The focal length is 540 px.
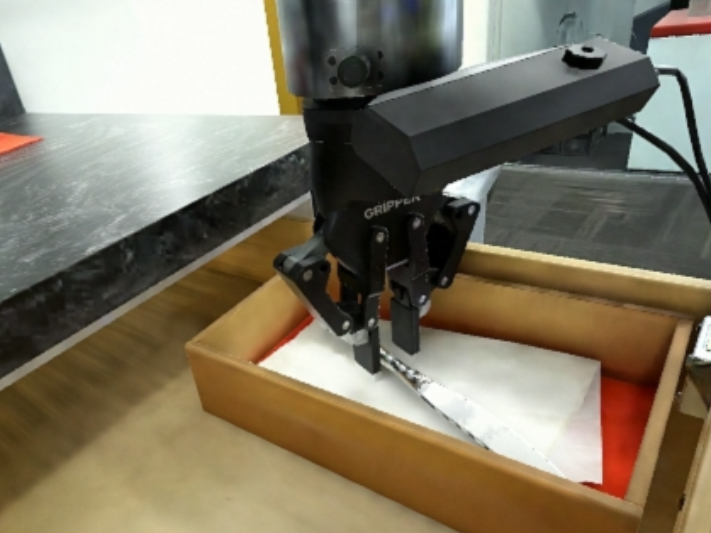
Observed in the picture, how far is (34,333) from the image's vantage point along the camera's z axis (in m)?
0.255

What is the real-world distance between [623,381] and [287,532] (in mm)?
229

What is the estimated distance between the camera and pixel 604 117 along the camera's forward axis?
0.841 ft

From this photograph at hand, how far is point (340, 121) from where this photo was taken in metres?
0.271

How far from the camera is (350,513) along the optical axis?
29.8 cm

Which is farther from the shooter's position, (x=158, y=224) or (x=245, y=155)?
(x=245, y=155)

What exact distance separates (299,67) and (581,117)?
0.122 metres

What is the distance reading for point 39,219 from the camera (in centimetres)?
33.6

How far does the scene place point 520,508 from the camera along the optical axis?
0.842 feet

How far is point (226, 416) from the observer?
36.1 cm

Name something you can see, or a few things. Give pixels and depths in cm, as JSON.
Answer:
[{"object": "silver knife", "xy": [523, 452], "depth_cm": 31.3}, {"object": "wooden tray", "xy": [452, 469], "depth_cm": 26.8}, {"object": "orange-red napkin", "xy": [9, 141], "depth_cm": 57.7}]

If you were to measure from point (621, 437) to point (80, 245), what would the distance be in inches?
12.75

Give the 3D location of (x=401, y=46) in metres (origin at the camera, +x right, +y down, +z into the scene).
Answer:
(0.017, -0.094, 0.249)

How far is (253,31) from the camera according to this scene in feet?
3.883

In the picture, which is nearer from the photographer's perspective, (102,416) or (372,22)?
(372,22)

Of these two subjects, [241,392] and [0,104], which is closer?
[241,392]

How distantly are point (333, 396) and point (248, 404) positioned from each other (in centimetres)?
7.3

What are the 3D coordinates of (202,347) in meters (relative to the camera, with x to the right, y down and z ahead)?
(-0.101, 0.054, 0.344)
